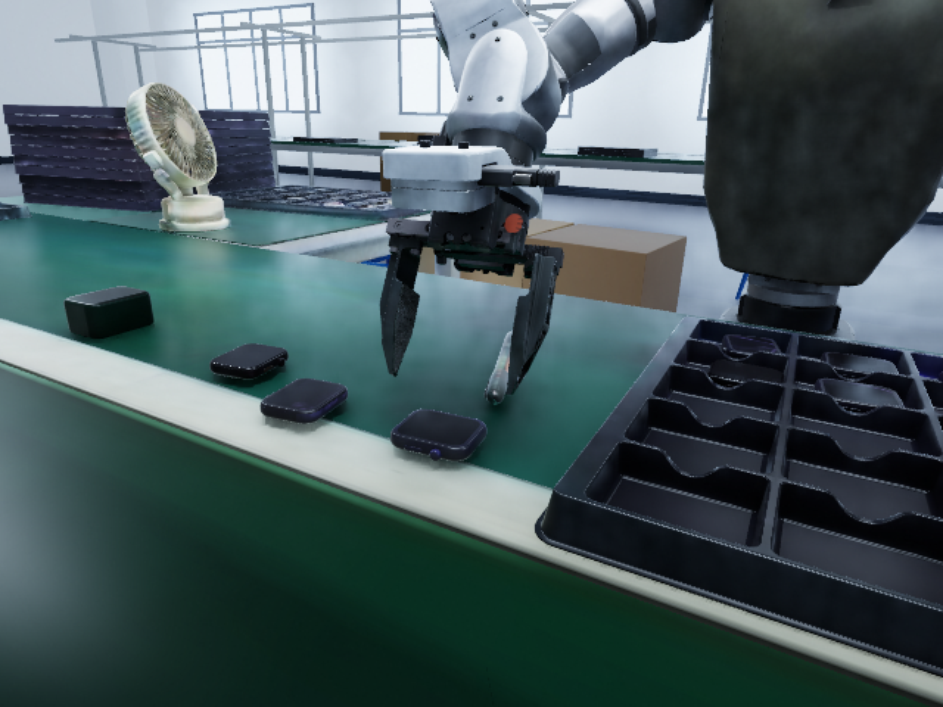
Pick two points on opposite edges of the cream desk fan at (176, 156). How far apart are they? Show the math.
True size: about 23.1 cm
Edge pixels: (152, 82), (201, 232)
Size in the image = sqrt((201 - 152)^2 + (232 - 82)^2) = 158 px
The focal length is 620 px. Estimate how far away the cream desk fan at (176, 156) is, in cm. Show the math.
Distance = focal length * true size / size in the image = 620 * 23.1 / 158 = 90.6 cm
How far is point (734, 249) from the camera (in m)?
0.60
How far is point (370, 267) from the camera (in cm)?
75.6
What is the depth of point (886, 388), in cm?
39.5
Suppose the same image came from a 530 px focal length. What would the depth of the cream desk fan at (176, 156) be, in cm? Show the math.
Distance = focal length * true size / size in the image = 530 * 23.1 / 158 = 77.5 cm
